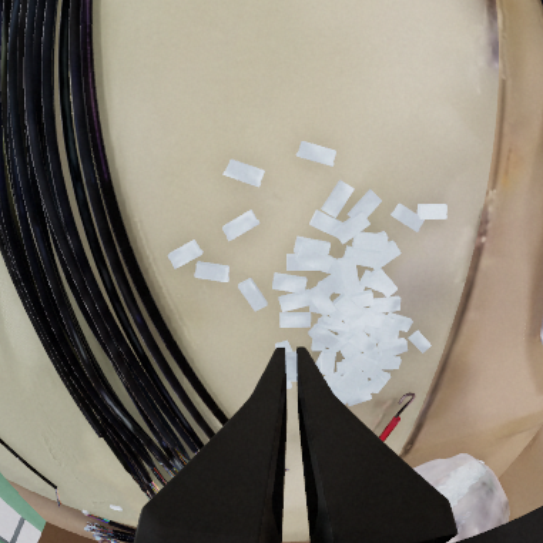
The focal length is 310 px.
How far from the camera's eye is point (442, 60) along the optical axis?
0.092m

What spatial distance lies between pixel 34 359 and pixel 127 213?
0.130 metres

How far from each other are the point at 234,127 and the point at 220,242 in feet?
0.152

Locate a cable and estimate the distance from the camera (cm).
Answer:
(208,401), 15.4 cm

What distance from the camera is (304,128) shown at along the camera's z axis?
0.107 meters

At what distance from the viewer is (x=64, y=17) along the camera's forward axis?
7.8cm

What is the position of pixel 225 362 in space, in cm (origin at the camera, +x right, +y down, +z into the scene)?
(-2.3, 4.6, 15.0)

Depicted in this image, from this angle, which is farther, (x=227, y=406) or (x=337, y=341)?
(x=227, y=406)

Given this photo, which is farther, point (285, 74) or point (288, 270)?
point (288, 270)

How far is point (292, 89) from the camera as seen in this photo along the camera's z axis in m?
0.101

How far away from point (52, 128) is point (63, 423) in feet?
0.679

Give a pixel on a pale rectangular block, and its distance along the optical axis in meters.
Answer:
[281, 284], 0.128 meters

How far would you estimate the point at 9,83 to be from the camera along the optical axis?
0.085m

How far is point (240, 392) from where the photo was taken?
15.8 cm

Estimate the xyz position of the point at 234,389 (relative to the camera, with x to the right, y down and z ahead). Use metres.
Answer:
(-0.020, 0.064, 0.158)

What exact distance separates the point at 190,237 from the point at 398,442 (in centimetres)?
19.1

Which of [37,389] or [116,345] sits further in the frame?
[37,389]

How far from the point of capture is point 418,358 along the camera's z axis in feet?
0.494

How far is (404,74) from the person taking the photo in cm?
9.6
